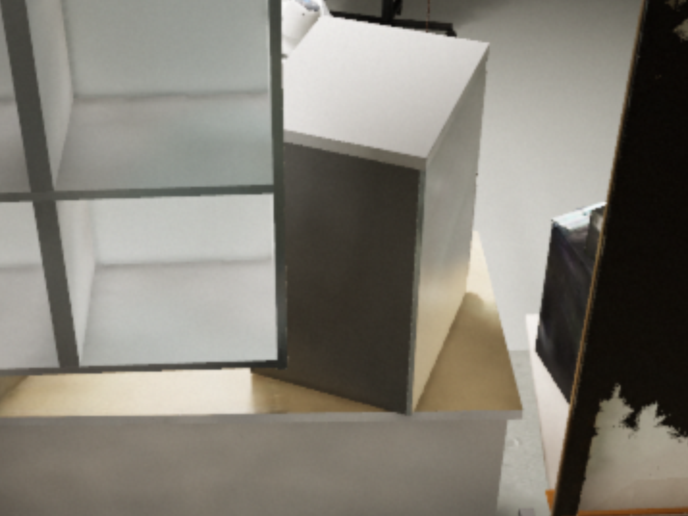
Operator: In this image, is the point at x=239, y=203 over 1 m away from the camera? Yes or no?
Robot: Yes.
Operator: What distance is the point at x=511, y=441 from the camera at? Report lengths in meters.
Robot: 3.82 m.
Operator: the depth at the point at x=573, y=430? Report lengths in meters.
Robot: 2.27 m.
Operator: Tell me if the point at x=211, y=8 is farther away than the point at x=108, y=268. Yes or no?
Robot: No.
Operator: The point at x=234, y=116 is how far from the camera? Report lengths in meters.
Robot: 2.04 m.
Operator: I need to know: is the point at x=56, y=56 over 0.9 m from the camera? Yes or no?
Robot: Yes.
